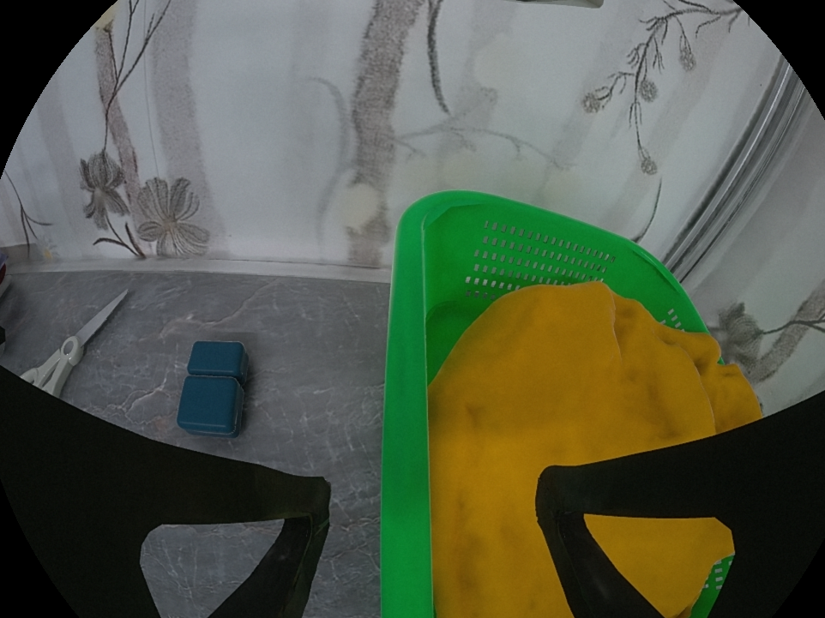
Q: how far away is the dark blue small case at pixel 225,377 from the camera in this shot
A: Approximately 16.6 cm
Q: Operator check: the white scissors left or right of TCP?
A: Left
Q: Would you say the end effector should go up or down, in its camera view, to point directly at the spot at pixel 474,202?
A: Up
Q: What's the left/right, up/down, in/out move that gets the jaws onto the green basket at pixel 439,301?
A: 0.9 cm right / 9.3 cm up / 17.5 cm forward
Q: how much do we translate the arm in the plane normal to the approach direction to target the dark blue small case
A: 12.8 cm left / 2.8 cm up
